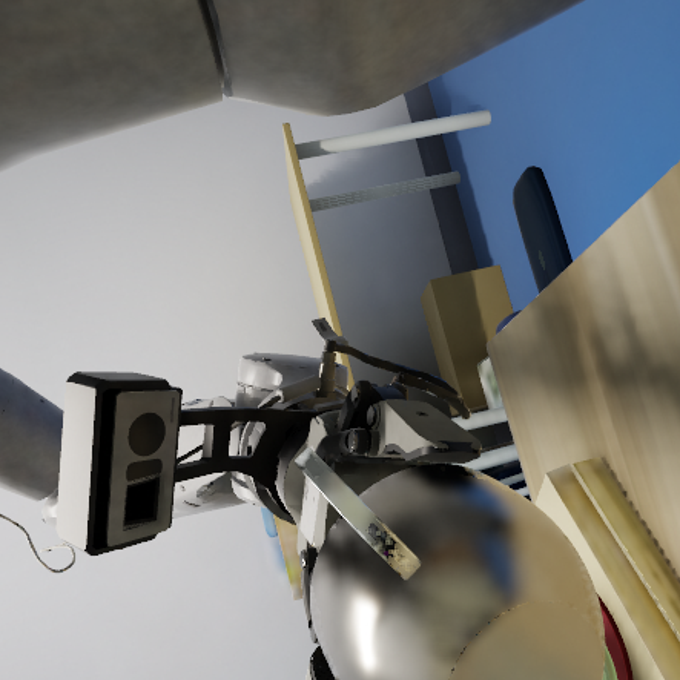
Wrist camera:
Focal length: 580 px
> Checking: how far is the surface at (x=49, y=13) from my camera right now, in millimeters? Return JSON.
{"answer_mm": 195}
> Find the distance between the shiny metal container at pixel (x=412, y=633) and the camera. Report lengths in millimeters. Return JSON.
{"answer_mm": 129}
> From where the camera is, is the surface at (x=349, y=643) the more distant one compared to the surface at (x=508, y=34)? Return JSON.
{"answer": false}
> Depth of the surface at (x=373, y=59) from the viewer, in millimeters? Return JSON.
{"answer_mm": 242}
> Tell me the distance between the camera and the surface at (x=671, y=613). Report lengths in millimeters. Return JSON.
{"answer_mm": 298}
> Who is nearer to the camera, the surface at (x=387, y=518) or the surface at (x=386, y=553)? Return JSON.
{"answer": "surface at (x=386, y=553)"}
> Please compute the straight-line distance between the surface at (x=49, y=13) and the shiny metal container at pixel (x=412, y=633). Report lengths in millimeters. Return JSON.
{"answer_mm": 207}
